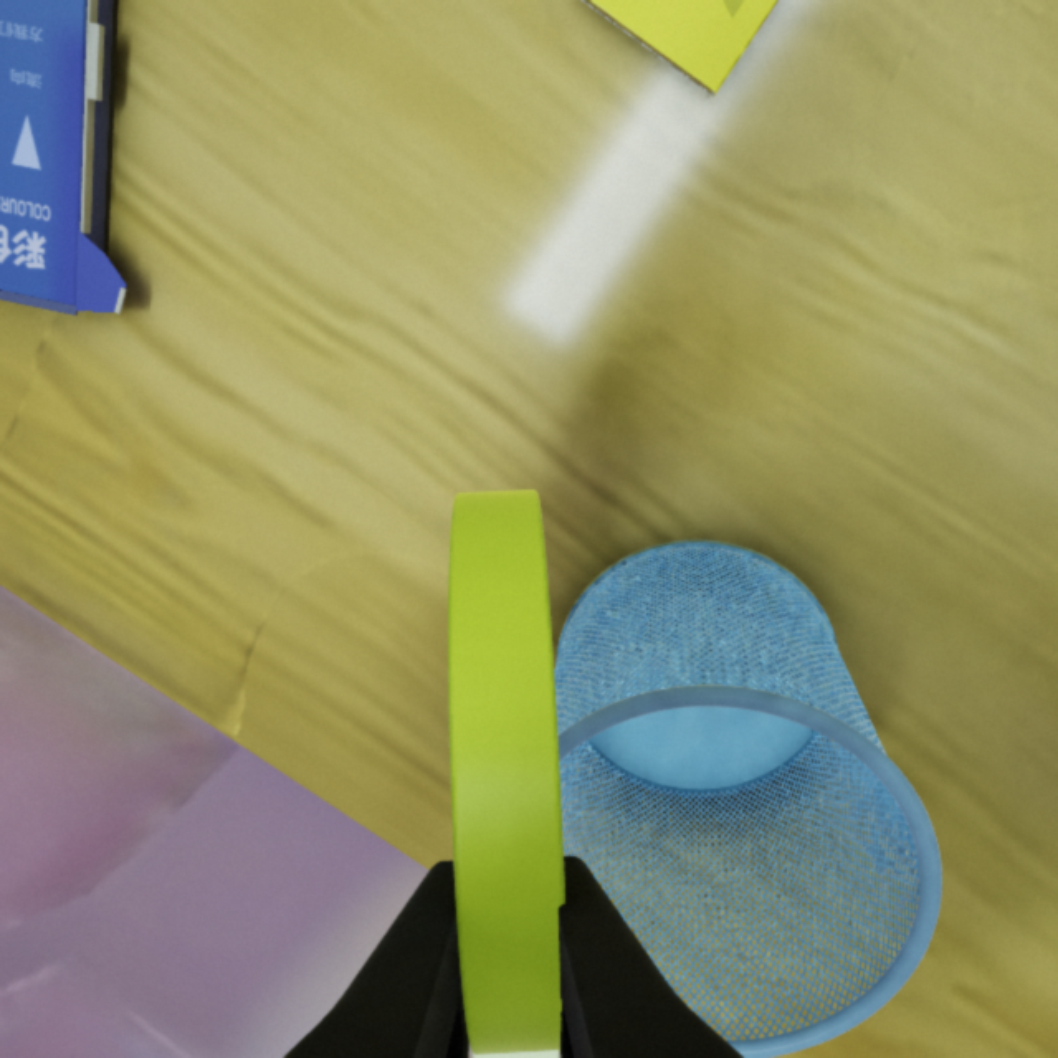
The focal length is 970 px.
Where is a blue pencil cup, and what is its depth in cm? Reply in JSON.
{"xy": [718, 690], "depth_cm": 18.4}
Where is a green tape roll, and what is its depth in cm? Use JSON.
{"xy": [511, 619], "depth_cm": 9.8}
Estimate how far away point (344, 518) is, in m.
0.29
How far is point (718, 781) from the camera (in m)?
0.30
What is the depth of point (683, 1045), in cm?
6.7
